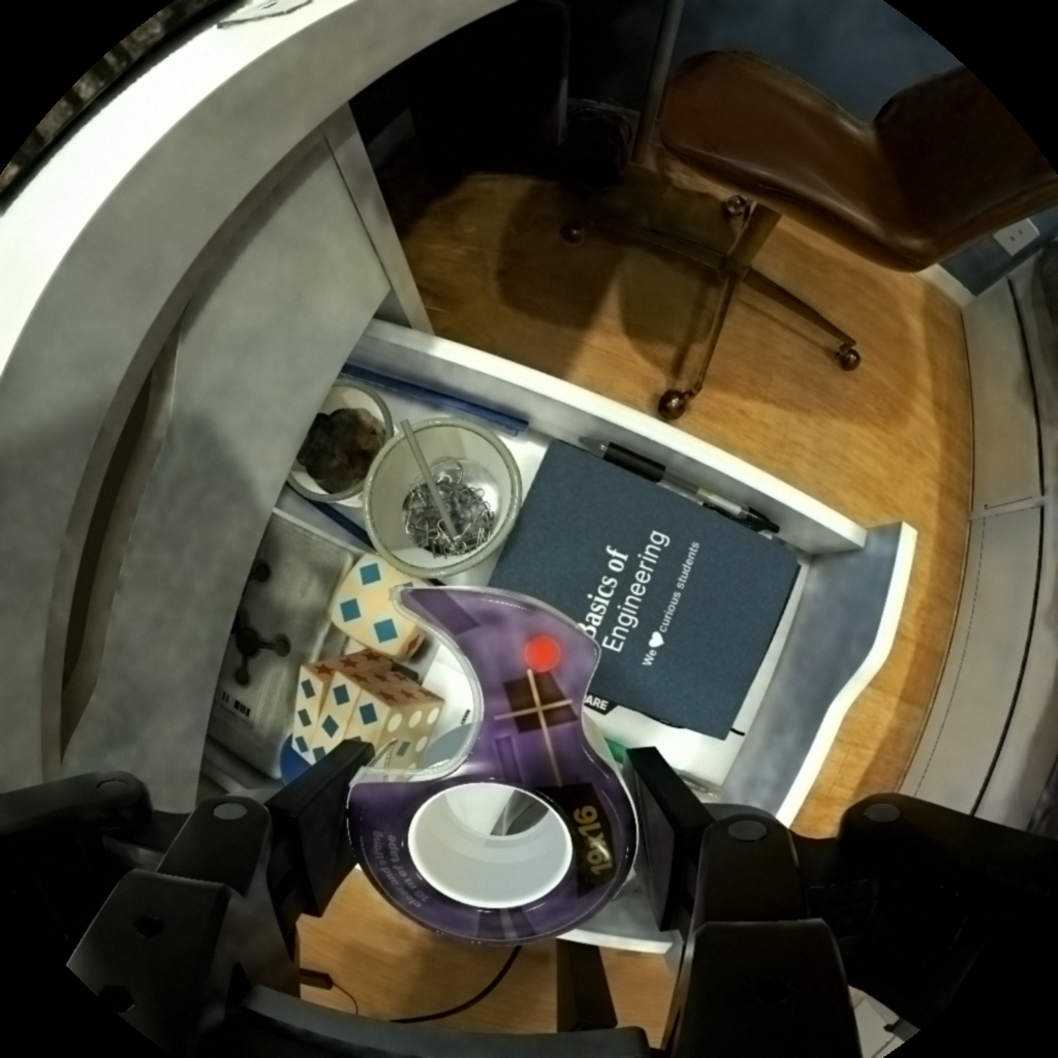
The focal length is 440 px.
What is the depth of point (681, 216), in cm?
87.8
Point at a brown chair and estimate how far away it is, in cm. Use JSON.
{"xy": [822, 155], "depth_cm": 38.4}
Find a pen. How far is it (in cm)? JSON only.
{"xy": [598, 445], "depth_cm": 25.2}
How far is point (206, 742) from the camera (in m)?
0.220
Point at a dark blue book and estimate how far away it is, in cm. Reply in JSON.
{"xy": [693, 665], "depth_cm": 24.1}
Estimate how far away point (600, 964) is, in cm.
44.1
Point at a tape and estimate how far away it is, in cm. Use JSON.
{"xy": [511, 901], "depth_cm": 6.1}
